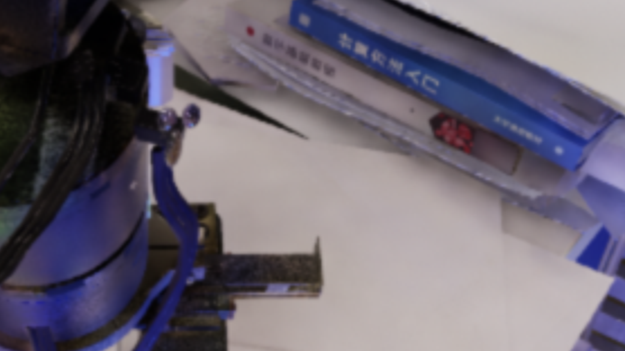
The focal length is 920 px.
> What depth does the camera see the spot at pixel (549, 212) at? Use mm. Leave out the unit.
616
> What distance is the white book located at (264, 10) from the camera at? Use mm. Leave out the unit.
709
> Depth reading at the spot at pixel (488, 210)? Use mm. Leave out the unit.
610
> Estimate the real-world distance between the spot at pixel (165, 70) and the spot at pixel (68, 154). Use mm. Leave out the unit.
166
